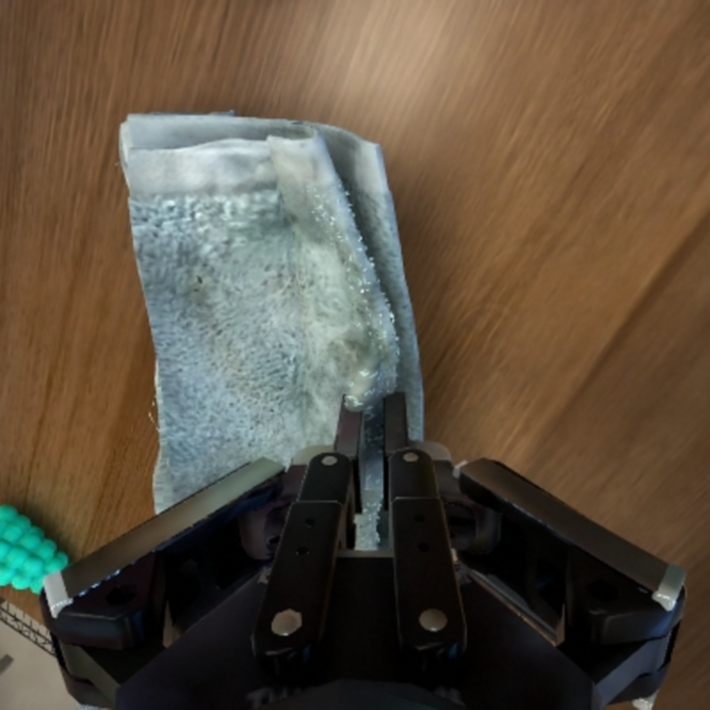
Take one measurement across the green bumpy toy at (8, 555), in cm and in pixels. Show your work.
Real size: about 4.2 cm
Edge pixels: (3, 585), (17, 511)
Size in pixels = sqrt((17 - 3)^2 + (585 - 511)^2) = 75 px
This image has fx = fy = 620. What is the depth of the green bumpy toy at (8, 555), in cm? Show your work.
Distance from the camera = focal length * real size / size in pixels = 620 * 4.2 / 75 = 34.7 cm
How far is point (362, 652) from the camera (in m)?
0.110
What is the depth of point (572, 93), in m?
0.193
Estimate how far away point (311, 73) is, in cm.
21.8
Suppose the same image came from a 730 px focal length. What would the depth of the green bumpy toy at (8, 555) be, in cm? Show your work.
Distance from the camera = focal length * real size / size in pixels = 730 * 4.2 / 75 = 40.9 cm
